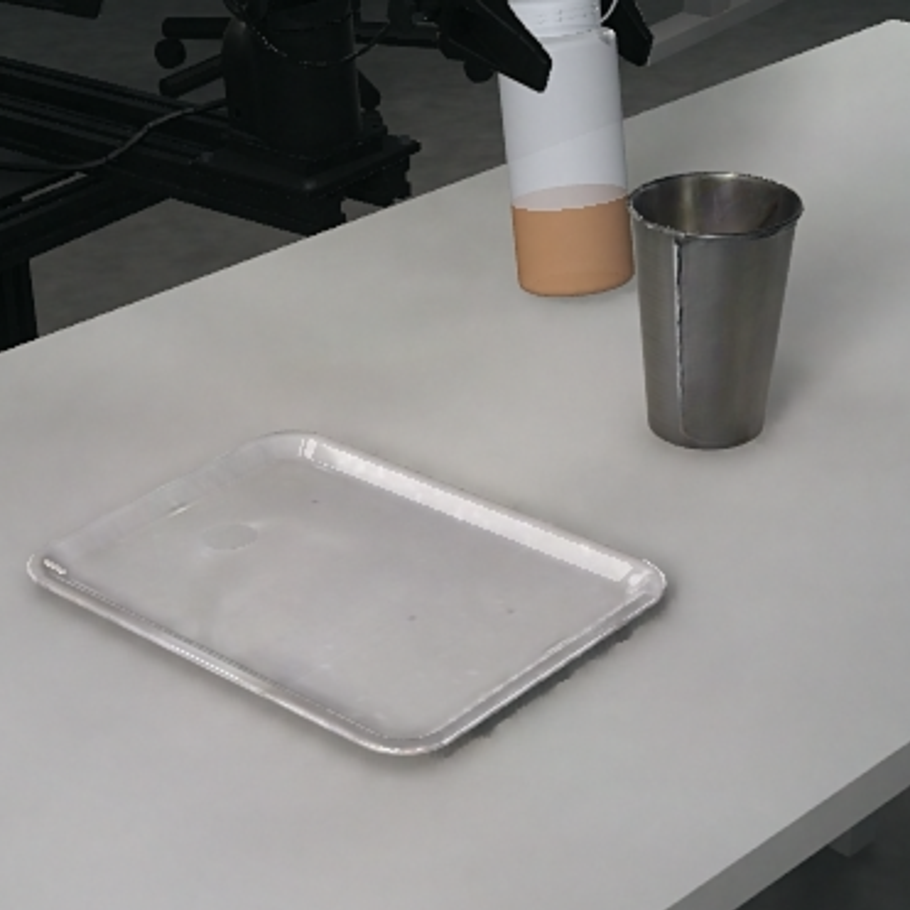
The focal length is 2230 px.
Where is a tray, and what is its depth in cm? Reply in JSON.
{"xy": [312, 626], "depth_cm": 100.5}
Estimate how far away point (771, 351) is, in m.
1.131
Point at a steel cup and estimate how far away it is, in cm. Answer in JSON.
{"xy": [690, 347], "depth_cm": 111.5}
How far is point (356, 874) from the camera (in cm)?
85.5
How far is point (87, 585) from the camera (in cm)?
104.6
